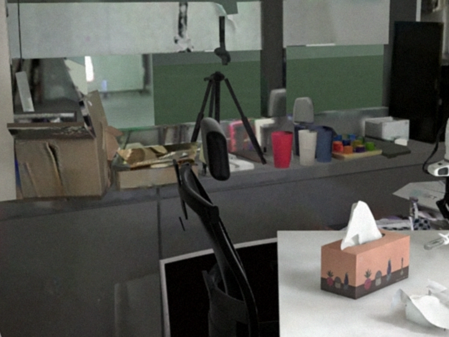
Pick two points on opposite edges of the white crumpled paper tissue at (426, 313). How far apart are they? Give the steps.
Physical size ~ 7.3 cm
Edge pixels: (423, 325), (431, 296)
Apparent size = sqrt((431 - 423)**2 + (325 - 296)**2) = 30 px
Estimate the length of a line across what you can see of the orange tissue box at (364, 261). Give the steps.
Physical size ~ 13.3 cm
Edge pixels: (359, 243), (373, 292)
Apparent size = sqrt((373 - 359)**2 + (292 - 243)**2) = 51 px
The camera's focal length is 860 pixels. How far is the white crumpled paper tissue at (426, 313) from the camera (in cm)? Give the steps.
Distance from the camera = focal length * physical size / apparent size = 860 * 7.3 / 30 = 209.3 cm
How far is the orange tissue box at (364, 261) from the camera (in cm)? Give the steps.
Distance from the camera = focal length * physical size / apparent size = 860 * 13.3 / 51 = 224.3 cm
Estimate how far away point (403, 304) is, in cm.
214.2
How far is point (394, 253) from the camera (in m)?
2.264
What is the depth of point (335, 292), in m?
2.210
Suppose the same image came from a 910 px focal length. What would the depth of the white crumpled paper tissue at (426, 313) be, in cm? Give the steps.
Distance from the camera = focal length * physical size / apparent size = 910 * 7.3 / 30 = 221.4 cm
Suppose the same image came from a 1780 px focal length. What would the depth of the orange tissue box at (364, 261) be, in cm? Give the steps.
Distance from the camera = focal length * physical size / apparent size = 1780 * 13.3 / 51 = 464.2 cm
